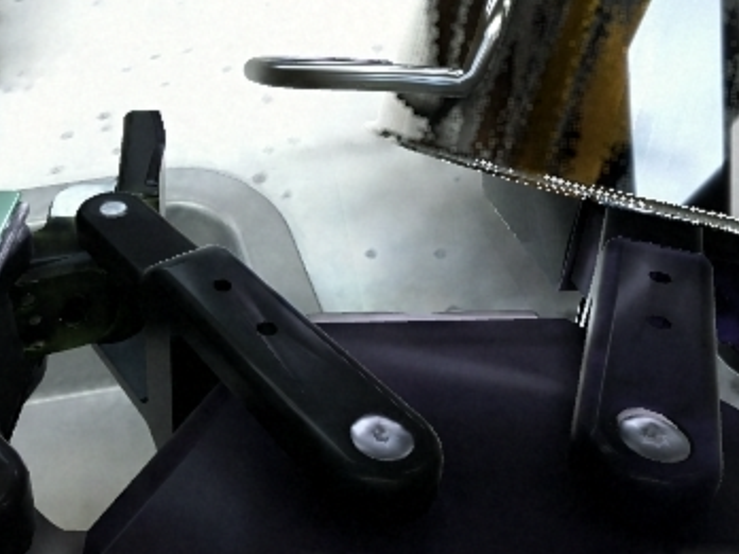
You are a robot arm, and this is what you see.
**Check whether the spot at pixel (466, 202) lies at a greater depth than the spot at pixel (591, 213). True or false?**
True.

**what depth is the spot at pixel (680, 43) at**
110 mm.

**Tell me the depth offset from the spot at pixel (415, 478) to the spot at pixel (39, 3).**
166 mm.

**what is distance of the spot at pixel (489, 355) to the camera**
101 mm.

**distance from camera to the spot at pixel (330, 270)?**
191 mm.

